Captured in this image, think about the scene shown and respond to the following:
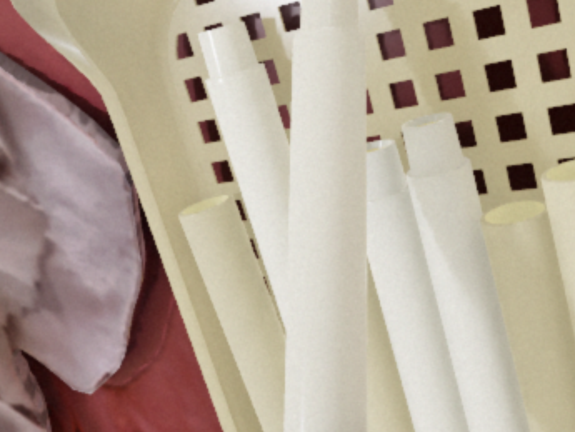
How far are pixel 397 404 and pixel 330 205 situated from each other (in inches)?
3.81

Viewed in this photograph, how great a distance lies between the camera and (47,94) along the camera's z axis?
29.9 centimetres

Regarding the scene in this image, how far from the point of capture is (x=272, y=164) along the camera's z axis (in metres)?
0.224

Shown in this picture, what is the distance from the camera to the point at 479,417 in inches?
8.52

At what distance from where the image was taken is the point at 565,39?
0.589 ft

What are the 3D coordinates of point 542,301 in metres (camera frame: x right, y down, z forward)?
(0.071, 0.024, 0.192)

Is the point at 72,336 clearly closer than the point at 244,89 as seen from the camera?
No

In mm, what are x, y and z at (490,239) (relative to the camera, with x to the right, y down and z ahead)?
(57, 7, 193)

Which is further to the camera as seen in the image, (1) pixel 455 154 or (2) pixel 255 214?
(2) pixel 255 214

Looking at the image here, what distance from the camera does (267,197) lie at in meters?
0.226

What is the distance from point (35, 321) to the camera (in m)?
0.352

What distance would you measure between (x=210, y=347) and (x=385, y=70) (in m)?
0.126

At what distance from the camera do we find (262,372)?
0.258m

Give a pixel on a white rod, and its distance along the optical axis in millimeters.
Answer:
(340, 99), 173 millimeters

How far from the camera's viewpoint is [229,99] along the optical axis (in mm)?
219

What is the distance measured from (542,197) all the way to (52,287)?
0.740ft

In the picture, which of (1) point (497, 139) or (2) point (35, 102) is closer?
(1) point (497, 139)

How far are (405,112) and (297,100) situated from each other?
0.156ft
